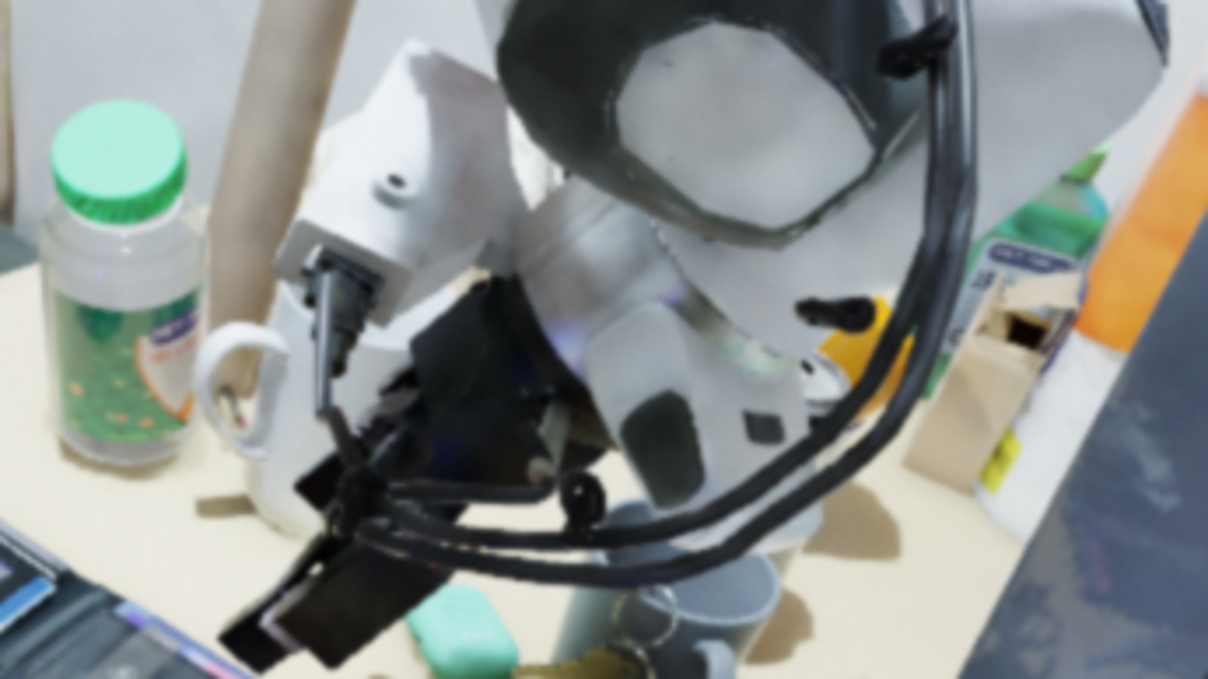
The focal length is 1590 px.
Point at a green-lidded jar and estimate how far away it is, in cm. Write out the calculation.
Position in the image: (141, 393)
Edge pixels: (42, 327), (205, 327)
Apparent size = 205 - 42 = 163 px
True size: about 7.7 cm
Distance = focal length * true size / apparent size = 1590 * 7.7 / 163 = 75.1 cm
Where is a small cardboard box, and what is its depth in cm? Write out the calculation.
Position in the image: (982, 362)
Edge pixels: (925, 479), (1049, 273)
Apparent size = sqrt((1049 - 925)^2 + (479 - 273)^2) = 240 px
True size: about 14.7 cm
Distance = focal length * true size / apparent size = 1590 * 14.7 / 240 = 97.4 cm
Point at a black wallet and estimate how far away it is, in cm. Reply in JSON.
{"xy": [110, 670], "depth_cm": 67.2}
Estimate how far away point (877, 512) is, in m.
0.964
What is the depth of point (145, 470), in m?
0.812
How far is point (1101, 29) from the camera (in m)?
0.380
